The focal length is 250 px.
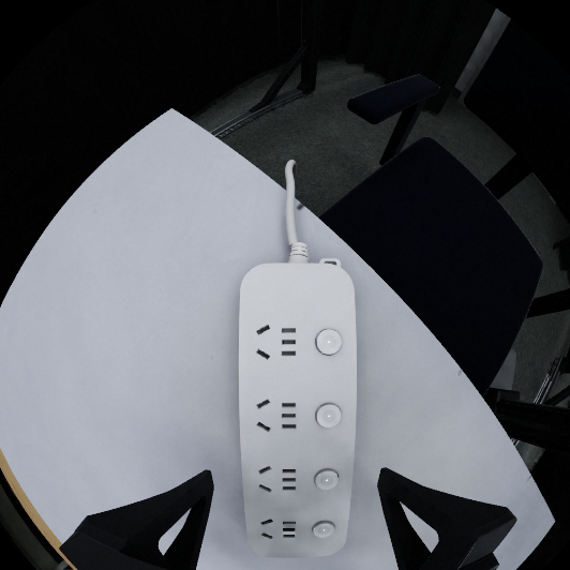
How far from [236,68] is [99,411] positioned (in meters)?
1.58

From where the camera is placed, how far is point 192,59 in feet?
2.61

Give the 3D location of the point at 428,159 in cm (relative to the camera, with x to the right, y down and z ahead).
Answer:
(33.1, -30.4, 47.5)

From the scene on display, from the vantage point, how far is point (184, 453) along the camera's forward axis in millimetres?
145

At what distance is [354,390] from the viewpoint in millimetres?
128

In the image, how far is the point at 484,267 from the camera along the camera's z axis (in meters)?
0.41

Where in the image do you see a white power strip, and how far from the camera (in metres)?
[291, 438], 0.122 metres

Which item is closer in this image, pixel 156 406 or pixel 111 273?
pixel 156 406

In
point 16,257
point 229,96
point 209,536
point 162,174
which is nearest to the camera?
point 209,536

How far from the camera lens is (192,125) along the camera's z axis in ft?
0.72

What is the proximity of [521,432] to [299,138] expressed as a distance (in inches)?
53.90

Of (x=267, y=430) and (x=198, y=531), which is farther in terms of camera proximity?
(x=267, y=430)

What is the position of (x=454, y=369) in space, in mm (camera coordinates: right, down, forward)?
(134, 63, 158)

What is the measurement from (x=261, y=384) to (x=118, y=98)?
48.91 inches

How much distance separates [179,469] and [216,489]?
0.03 m

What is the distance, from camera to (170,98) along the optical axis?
0.90 meters

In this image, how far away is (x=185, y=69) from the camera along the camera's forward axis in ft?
2.65

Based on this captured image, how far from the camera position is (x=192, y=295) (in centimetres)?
17.5
